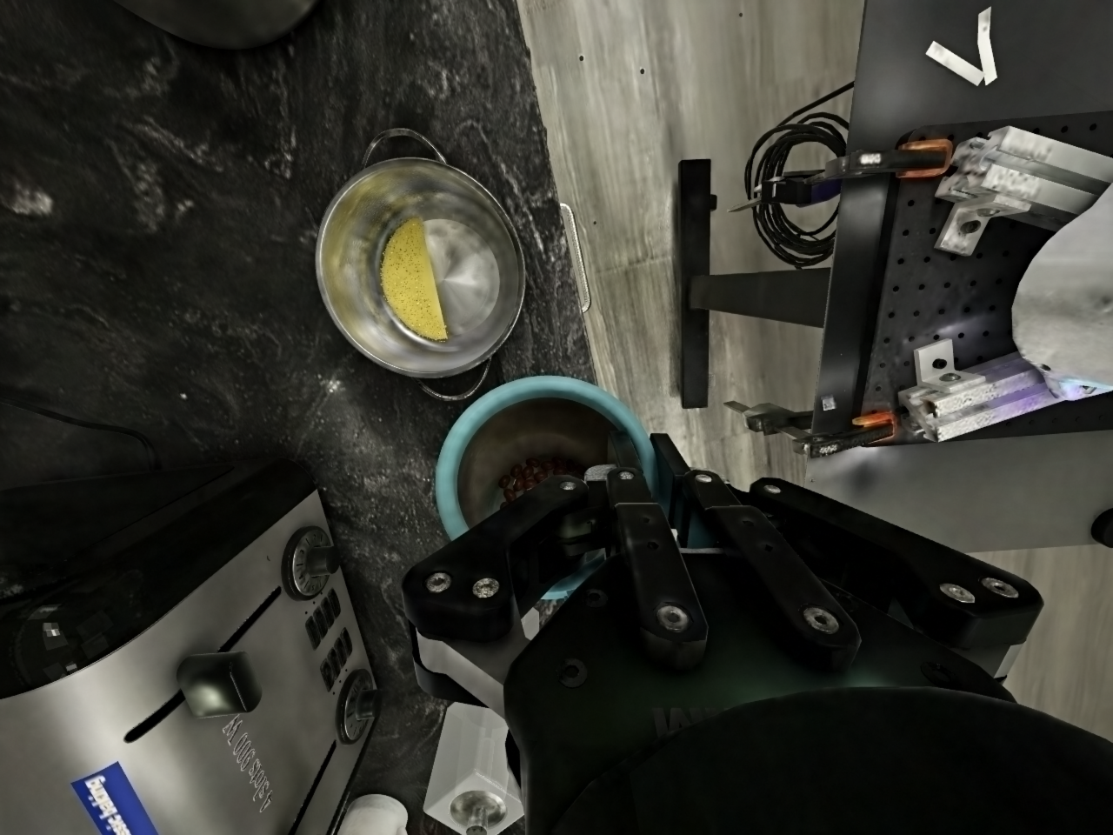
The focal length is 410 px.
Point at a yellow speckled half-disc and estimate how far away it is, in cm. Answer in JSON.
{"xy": [409, 261], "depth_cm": 28.4}
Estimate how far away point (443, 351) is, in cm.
30.0
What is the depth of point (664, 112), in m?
1.009
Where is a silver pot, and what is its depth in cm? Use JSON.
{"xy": [489, 303], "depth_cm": 29.6}
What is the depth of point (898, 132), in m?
0.375
